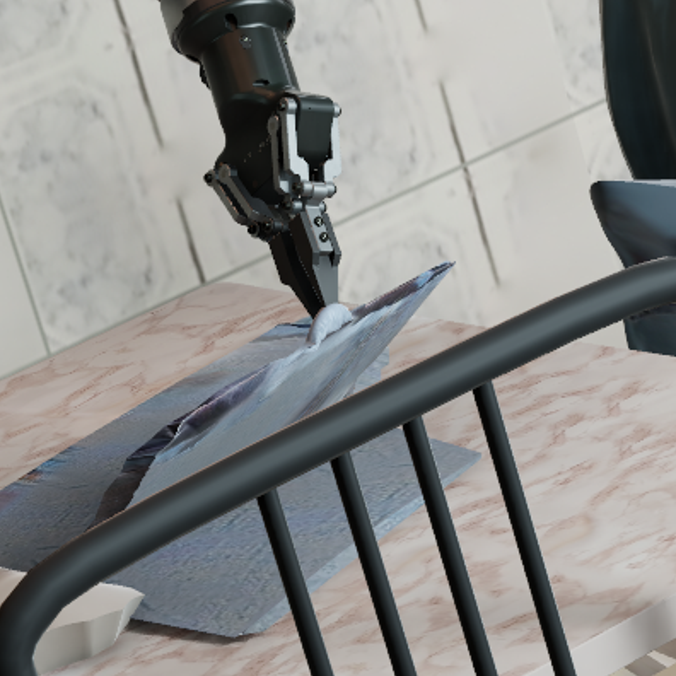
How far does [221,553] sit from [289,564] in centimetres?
44.4

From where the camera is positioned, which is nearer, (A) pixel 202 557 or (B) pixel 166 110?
(A) pixel 202 557

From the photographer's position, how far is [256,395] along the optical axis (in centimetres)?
201.5

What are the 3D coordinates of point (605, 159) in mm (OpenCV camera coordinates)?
(261, -174, 3586)

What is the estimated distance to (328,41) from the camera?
3.40 metres

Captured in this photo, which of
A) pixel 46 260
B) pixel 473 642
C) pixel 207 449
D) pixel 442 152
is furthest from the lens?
pixel 442 152

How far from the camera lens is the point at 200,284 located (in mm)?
3356

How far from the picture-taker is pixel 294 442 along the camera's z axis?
1.59 m

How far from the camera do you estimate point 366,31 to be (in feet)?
11.23

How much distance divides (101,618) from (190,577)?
0.08 meters

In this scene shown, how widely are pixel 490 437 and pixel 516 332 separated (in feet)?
0.16

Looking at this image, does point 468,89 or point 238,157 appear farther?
point 468,89

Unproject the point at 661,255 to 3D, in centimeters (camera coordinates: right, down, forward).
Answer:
(22.0, -5.6, 249.8)

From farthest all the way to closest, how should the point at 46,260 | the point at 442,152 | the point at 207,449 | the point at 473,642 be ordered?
1. the point at 442,152
2. the point at 46,260
3. the point at 207,449
4. the point at 473,642

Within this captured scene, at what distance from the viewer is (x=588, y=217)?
3582mm

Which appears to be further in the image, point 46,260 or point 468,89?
point 468,89

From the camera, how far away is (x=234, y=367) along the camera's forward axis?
236.2 centimetres

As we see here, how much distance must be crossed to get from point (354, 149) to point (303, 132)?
4.600ft

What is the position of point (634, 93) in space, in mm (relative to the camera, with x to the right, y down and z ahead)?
(206, -171, 2556)

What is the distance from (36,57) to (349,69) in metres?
0.33

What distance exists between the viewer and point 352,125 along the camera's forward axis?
3426mm

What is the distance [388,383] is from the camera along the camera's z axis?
5.327 ft

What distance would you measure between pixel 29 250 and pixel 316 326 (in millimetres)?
1279
